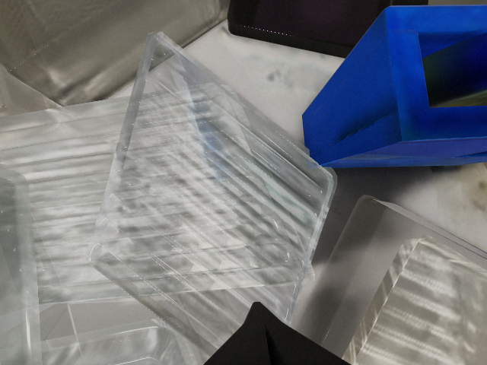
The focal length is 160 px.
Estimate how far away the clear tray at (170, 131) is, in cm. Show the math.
Physical span ≈ 15.1 cm
Edge pixels: (118, 142), (303, 285)
Span in the image = √((303 − 118)² + (285 − 142)²) = 234 px
Depth = focal length × physical span / span in the image = 160 × 15.1 / 234 = 10.3 cm
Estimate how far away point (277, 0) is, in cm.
13.4
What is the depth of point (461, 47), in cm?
5.6
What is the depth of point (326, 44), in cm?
13.1
